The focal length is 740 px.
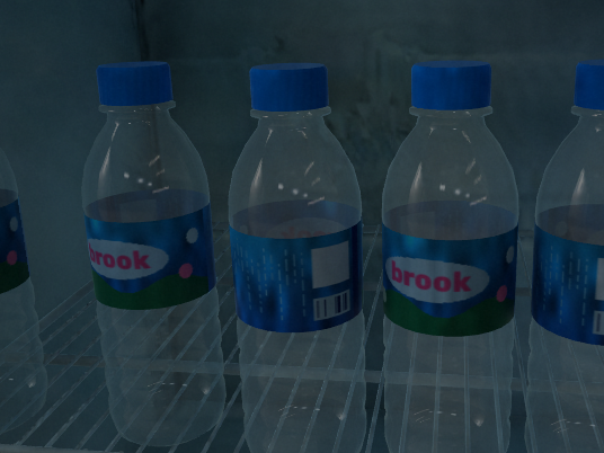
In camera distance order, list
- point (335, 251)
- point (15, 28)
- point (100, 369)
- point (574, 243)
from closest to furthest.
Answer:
1. point (574, 243)
2. point (335, 251)
3. point (15, 28)
4. point (100, 369)

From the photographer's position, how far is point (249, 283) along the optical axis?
0.970 ft

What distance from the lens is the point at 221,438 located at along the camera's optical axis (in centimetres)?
71.8

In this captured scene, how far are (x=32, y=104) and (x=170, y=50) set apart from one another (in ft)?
0.619

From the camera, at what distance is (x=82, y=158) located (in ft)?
1.932

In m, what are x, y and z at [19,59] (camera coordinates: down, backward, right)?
(-0.111, -0.504, -0.187)

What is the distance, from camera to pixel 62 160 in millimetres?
560

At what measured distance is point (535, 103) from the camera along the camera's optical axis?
0.627 metres

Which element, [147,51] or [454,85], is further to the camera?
[147,51]

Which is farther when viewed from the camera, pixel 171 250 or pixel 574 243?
pixel 171 250

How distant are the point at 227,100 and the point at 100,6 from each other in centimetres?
13.5

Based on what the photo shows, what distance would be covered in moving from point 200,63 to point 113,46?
79mm

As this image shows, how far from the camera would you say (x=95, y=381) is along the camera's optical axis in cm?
61.8

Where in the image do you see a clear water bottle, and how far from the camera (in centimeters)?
(432, 417), 29.6 centimeters

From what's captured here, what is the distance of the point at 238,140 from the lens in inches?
27.25

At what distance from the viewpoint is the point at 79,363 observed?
44.9cm

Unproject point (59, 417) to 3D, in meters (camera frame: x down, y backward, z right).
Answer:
(0.141, -0.565, -0.179)

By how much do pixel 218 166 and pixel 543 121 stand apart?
0.299m
